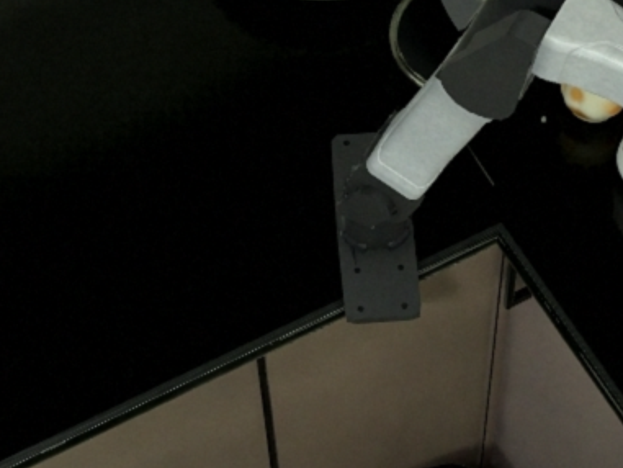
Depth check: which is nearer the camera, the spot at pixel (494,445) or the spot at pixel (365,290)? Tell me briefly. Should be the spot at pixel (365,290).
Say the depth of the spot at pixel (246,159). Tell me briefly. Around 1.86 meters.
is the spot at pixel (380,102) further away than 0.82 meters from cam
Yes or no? Yes.
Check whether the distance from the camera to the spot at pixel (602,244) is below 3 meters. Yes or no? Yes.
